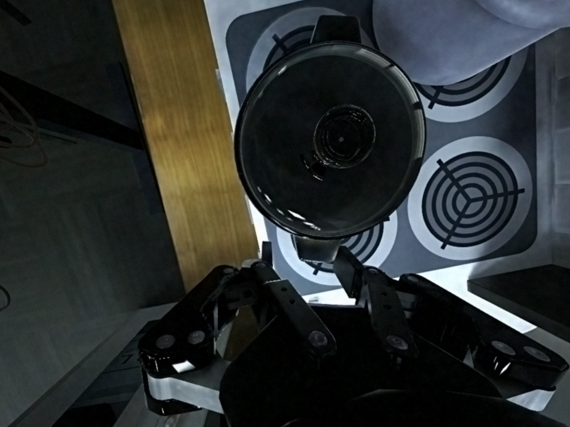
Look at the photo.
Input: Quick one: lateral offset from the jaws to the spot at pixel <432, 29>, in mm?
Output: right 77 mm
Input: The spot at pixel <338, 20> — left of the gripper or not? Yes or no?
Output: no
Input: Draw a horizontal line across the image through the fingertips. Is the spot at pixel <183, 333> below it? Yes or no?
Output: yes
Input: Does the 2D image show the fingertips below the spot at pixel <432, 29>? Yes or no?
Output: yes
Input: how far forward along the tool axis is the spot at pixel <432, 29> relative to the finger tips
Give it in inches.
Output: 0.4 in
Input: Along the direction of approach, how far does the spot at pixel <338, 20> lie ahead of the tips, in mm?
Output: 10 mm
